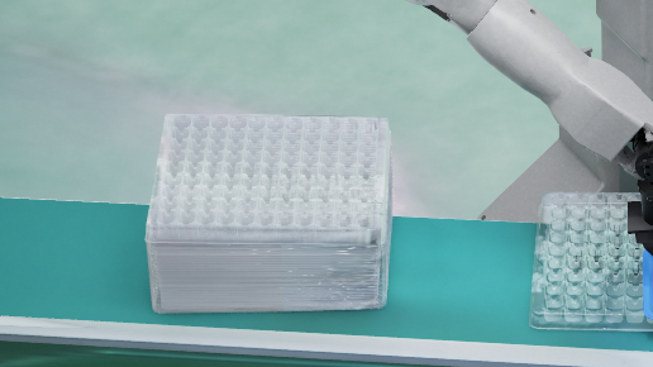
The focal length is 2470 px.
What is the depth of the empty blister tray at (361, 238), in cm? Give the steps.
Real size ≈ 36.1 cm
Edge pixels: (154, 177), (388, 181)
Size in the image = sqrt((388 - 154)^2 + (181 - 177)^2) = 234 px
Depth = focal length * real size / size in the image = 2470 * 36.1 / 234 = 381.1 cm
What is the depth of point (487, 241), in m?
3.921
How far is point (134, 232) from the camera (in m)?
3.992
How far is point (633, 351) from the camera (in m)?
3.692
